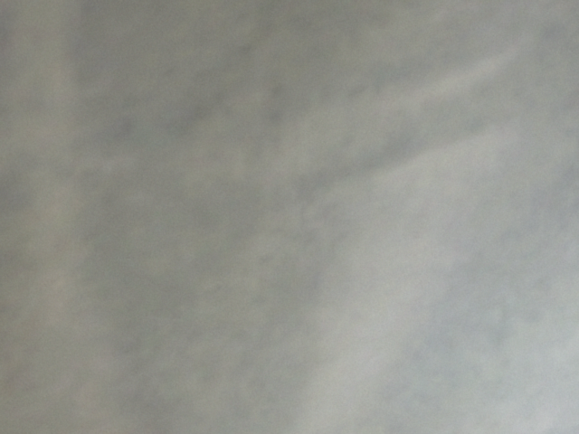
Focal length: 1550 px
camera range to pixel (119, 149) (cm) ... 24.6
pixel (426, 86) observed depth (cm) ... 27.3
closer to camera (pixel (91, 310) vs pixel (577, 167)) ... pixel (91, 310)
